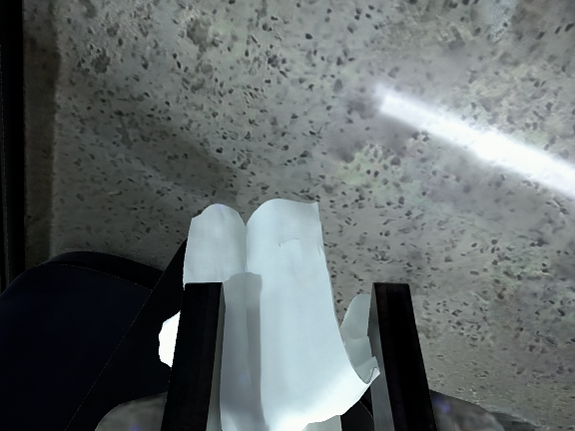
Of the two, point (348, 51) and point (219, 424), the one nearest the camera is point (219, 424).
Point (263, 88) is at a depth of 11 in.
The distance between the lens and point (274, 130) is 11 in.
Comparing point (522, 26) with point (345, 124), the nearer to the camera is point (522, 26).
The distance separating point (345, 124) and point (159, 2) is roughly 4 in.
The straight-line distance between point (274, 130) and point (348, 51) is 2 in.
